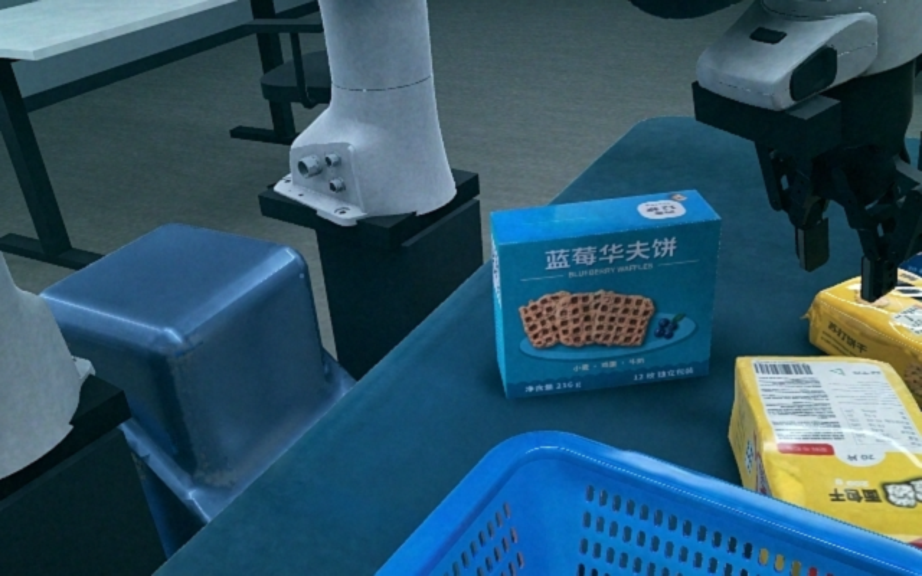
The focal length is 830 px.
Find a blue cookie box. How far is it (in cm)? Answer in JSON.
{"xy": [628, 314], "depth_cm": 62.6}
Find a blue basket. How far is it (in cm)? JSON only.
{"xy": [555, 473], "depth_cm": 44.5}
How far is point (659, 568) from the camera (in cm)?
42.9
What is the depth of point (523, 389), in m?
0.65
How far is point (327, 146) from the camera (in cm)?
91.9
